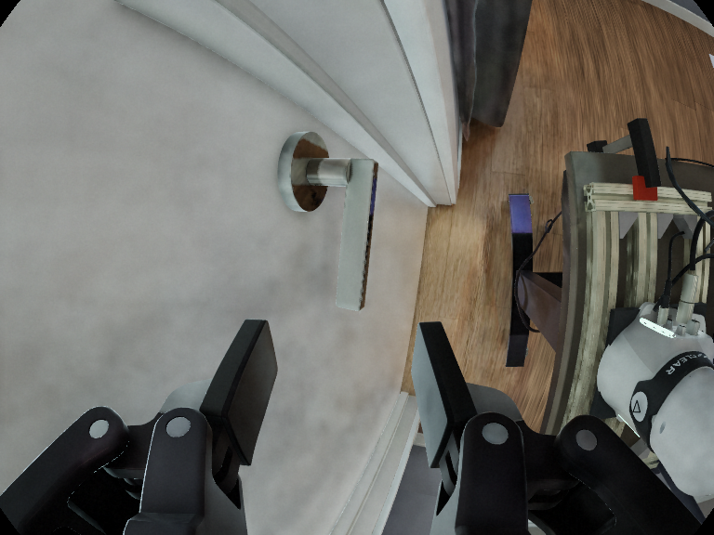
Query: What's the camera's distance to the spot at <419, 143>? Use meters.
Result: 0.334m
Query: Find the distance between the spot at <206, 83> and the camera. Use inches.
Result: 5.0in
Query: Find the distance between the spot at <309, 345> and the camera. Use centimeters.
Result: 30.4cm
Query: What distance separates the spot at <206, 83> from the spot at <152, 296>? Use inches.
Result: 4.6in
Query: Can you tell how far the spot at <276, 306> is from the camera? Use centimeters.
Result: 23.6cm
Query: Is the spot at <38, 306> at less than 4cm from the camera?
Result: No
